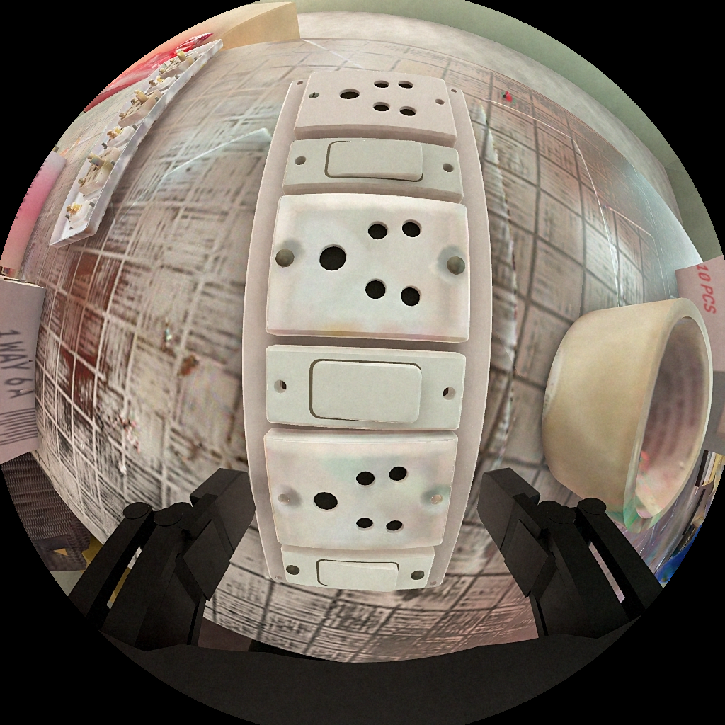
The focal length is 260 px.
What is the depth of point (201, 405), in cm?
9.3
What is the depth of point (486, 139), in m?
0.091
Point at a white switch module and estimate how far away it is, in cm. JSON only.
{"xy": [396, 386], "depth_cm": 6.6}
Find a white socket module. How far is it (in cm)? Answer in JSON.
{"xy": [396, 500], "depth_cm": 7.0}
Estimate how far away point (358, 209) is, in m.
0.064
